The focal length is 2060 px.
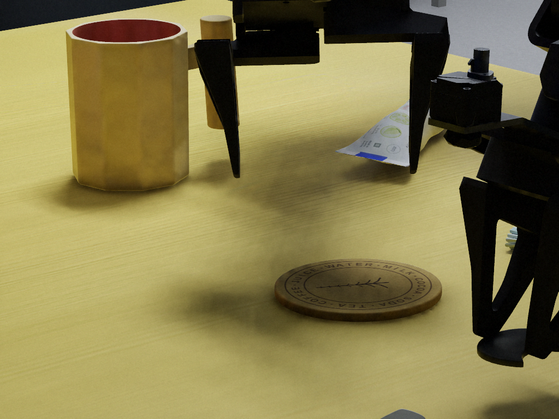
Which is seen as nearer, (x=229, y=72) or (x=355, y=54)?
(x=229, y=72)

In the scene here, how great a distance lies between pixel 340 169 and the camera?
1447 mm

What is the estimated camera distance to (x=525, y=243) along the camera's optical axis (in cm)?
106.4

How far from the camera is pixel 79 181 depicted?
141.6 cm

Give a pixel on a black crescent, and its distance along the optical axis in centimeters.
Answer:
(508,347), 102.8 centimeters

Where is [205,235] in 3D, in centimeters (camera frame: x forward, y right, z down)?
(130.7, -4.7, 1.7)

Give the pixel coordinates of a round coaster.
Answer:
(337, 288)

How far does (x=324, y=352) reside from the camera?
3.640 ft

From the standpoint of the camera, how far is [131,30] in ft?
4.741

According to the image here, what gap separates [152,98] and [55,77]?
1.156 feet

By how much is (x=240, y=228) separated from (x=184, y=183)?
4.34 inches

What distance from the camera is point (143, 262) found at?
4.126 ft

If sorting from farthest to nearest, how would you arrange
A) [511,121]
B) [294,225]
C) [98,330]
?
1. [294,225]
2. [98,330]
3. [511,121]

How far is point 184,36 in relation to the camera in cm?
140.2

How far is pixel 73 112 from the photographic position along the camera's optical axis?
1406mm

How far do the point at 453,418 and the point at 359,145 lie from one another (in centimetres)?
44.2

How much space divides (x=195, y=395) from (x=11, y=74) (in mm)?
734

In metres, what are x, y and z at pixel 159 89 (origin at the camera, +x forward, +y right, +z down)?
(1.387, -0.081, -0.081)

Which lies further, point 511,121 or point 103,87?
point 103,87
